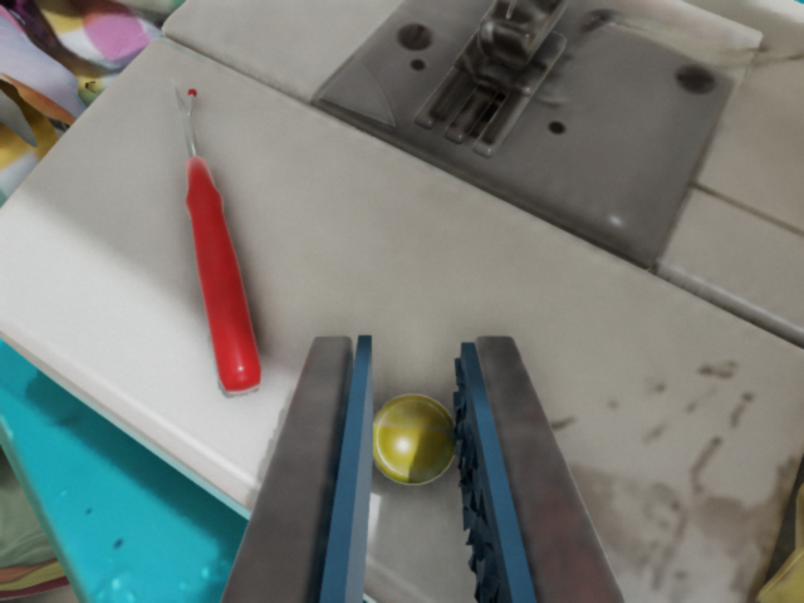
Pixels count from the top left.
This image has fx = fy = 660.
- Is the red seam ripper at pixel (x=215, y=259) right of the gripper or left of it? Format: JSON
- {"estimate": "left"}
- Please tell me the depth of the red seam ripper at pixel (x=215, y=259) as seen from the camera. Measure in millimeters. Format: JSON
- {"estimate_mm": 130}
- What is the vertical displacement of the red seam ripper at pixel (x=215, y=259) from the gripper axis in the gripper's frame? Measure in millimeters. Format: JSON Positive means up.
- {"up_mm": 12}
